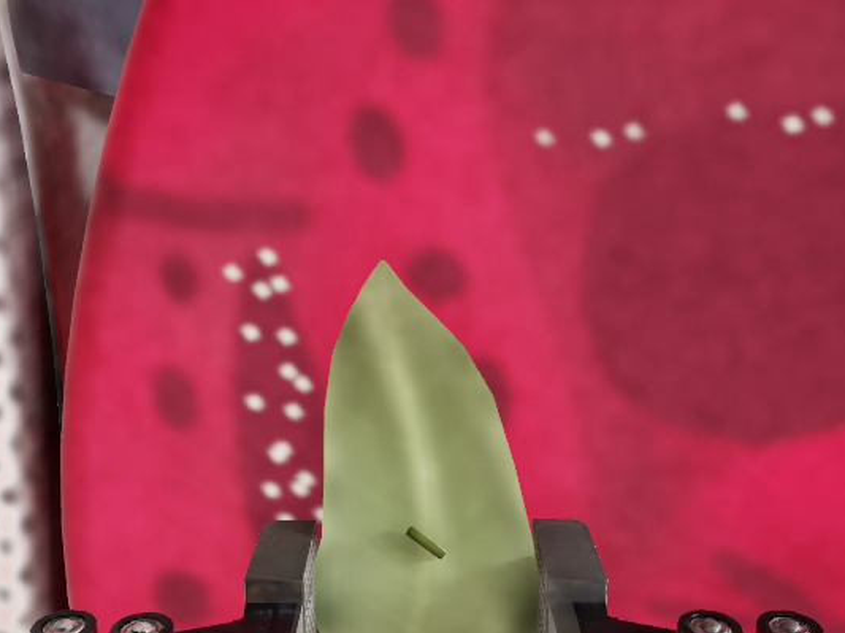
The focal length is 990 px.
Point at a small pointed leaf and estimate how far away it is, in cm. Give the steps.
Pixel: (398, 511)
Edge pixels: (323, 447), (508, 447)
Size in pixels = 508 - 323 = 185 px
Physical size: about 2.6 cm
Distance = focal length * physical size / size in pixels = 990 * 2.6 / 185 = 13.9 cm
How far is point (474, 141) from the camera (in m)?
0.171
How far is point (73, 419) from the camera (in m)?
0.195
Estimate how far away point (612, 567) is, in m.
0.190
